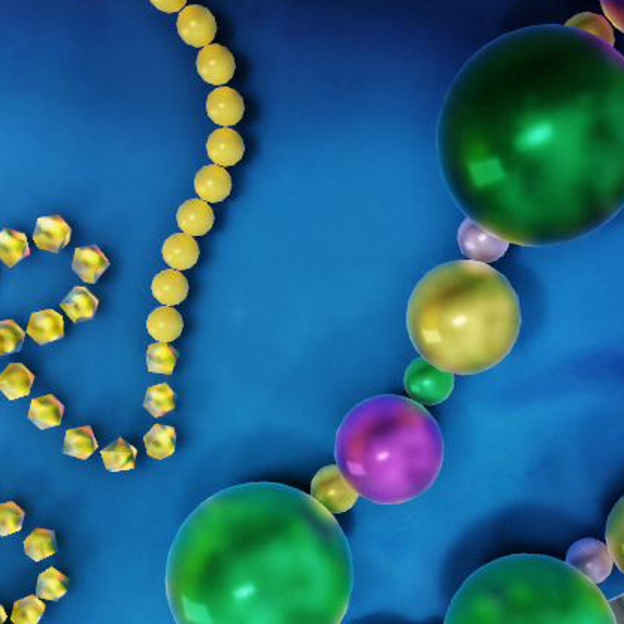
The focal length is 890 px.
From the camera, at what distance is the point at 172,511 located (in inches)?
10.15

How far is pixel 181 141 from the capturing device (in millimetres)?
236

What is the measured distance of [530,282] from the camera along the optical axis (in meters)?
0.245

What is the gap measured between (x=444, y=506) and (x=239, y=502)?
68mm

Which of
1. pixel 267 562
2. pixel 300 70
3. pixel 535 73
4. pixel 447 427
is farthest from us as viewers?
pixel 447 427

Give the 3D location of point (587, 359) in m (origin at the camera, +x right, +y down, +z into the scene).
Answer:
(0.079, 0.013, 0.250)

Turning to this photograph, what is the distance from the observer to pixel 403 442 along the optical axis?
22.4 cm

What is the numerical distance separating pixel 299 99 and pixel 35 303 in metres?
0.088

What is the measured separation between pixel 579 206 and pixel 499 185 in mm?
18

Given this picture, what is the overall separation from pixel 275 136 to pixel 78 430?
0.094 metres

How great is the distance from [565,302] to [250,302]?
0.088 metres

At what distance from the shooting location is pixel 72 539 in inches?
10.20

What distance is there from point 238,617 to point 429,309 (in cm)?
8.8

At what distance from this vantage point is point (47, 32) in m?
0.230

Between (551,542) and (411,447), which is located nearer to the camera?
(411,447)

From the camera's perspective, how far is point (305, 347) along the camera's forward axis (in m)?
0.248

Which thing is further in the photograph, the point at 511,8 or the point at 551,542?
the point at 551,542

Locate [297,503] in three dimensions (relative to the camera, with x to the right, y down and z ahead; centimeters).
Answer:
(-0.4, 4.9, 22.6)

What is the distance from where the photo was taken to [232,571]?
212 millimetres

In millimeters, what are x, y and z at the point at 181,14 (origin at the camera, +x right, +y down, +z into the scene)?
(-30, -69, 222)

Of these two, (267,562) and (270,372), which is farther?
(270,372)

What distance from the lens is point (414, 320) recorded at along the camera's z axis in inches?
8.84

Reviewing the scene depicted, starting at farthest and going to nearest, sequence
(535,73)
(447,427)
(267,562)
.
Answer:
(447,427)
(267,562)
(535,73)
